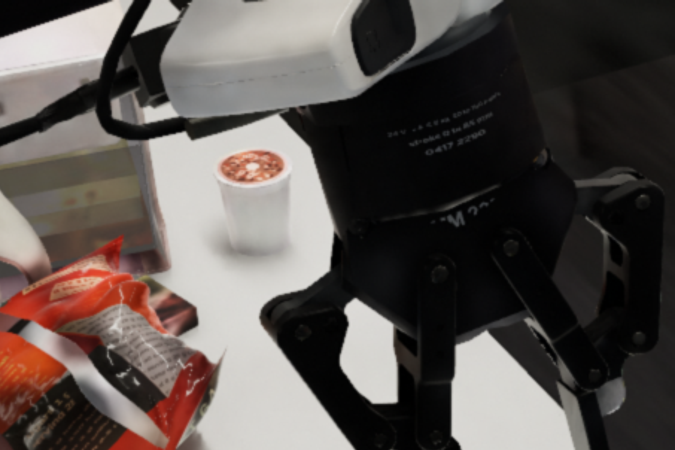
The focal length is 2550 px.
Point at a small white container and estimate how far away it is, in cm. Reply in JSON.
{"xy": [265, 221], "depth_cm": 144.3}
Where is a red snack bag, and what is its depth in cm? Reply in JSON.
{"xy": [97, 403], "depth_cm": 124.4}
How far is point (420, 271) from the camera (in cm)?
82.6
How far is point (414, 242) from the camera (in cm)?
82.7
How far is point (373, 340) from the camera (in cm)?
137.7
